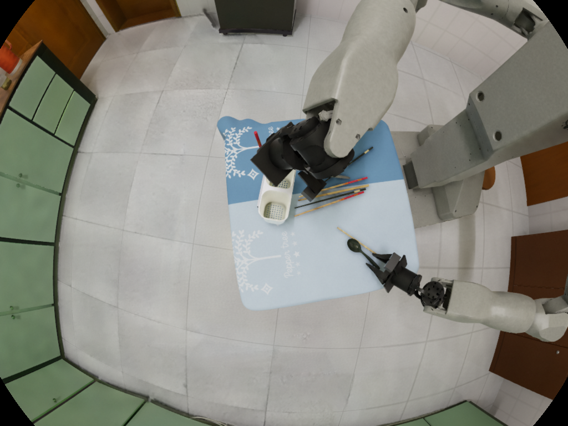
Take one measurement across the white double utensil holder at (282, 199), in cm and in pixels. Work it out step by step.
True span: about 7.8 cm
Opposite edges: (259, 192), (291, 198)
Apparent span = sqrt((291 - 259)^2 + (198 - 192)^2) = 33 px
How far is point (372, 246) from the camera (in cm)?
65.5
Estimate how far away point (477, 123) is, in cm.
44.4
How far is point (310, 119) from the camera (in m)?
0.24
